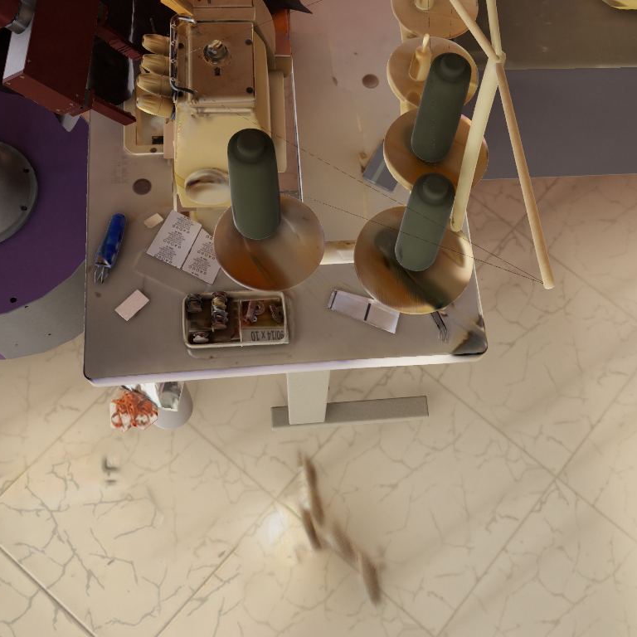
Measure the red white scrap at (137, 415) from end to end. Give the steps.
Physical size ~ 8.6 cm
Opposite edges: (110, 406), (155, 421)
Apparent size = sqrt((155 - 110)**2 + (421 - 406)**2) = 47 px
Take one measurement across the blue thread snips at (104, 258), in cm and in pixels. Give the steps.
Physical size ~ 10.7 cm
Opposite edges: (94, 283), (123, 215)
Apparent size = sqrt((123 - 94)**2 + (283 - 215)**2) = 74 px
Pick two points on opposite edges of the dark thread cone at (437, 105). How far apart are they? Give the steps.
Physical size ~ 4.8 cm
Opposite edges: (420, 101), (461, 112)
Apparent size = sqrt((461 - 420)**2 + (112 - 101)**2) = 42 px
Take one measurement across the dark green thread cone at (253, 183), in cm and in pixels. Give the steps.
Physical size ~ 5.1 cm
Opposite edges: (229, 186), (278, 181)
Apparent size = sqrt((278 - 229)**2 + (186 - 181)**2) = 49 px
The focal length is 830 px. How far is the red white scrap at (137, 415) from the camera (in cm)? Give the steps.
Distance from the camera = focal length * physical size / apparent size = 830 * 8.6 / 47 = 151.9 cm
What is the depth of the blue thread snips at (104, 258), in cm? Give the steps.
Distance from the camera = focal length * physical size / apparent size = 830 * 10.7 / 74 = 120.0 cm
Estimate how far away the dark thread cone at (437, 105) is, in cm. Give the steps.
Distance from the camera = focal length * physical size / apparent size = 830 * 4.8 / 42 = 94.9 cm
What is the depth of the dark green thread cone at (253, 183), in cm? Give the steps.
Distance from the camera = focal length * physical size / apparent size = 830 * 5.1 / 49 = 86.4 cm
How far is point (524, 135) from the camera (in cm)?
157.4
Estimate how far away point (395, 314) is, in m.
1.176
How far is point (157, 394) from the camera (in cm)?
151.4
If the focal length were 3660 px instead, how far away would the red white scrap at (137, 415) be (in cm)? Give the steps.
Distance from the camera = focal length * physical size / apparent size = 3660 * 8.6 / 47 = 669.7 cm
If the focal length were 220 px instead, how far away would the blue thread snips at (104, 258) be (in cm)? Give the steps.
Distance from the camera = focal length * physical size / apparent size = 220 * 10.7 / 74 = 31.8 cm
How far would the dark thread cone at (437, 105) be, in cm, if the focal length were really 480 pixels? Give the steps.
Distance from the camera = focal length * physical size / apparent size = 480 * 4.8 / 42 = 54.9 cm
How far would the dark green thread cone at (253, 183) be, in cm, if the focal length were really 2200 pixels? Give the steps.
Distance from the camera = focal length * physical size / apparent size = 2200 * 5.1 / 49 = 229.0 cm
